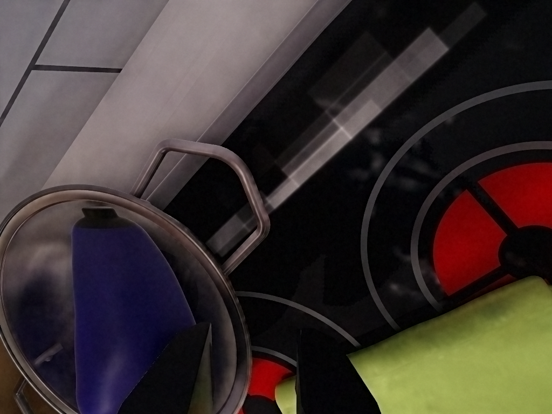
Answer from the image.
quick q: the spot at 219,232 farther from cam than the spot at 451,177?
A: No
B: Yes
B
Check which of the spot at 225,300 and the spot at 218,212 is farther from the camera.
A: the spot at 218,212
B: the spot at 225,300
A
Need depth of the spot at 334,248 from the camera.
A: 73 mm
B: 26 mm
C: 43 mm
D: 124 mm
D
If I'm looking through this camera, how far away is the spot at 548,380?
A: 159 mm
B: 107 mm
B
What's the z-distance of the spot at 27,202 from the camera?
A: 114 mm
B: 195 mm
A
